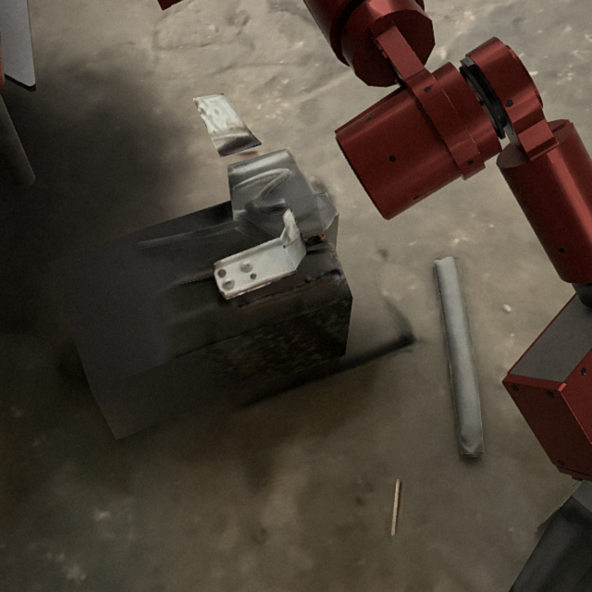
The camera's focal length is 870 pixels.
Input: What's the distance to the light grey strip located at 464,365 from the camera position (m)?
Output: 0.802 m
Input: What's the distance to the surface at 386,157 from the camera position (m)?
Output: 0.429 m
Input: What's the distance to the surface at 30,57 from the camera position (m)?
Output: 0.830 m
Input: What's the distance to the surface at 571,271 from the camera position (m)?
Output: 0.469 m
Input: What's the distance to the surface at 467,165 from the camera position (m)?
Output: 0.433 m
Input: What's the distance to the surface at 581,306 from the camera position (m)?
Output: 0.491 m
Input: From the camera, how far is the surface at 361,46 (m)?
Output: 0.481 m
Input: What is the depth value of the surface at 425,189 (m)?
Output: 0.441 m
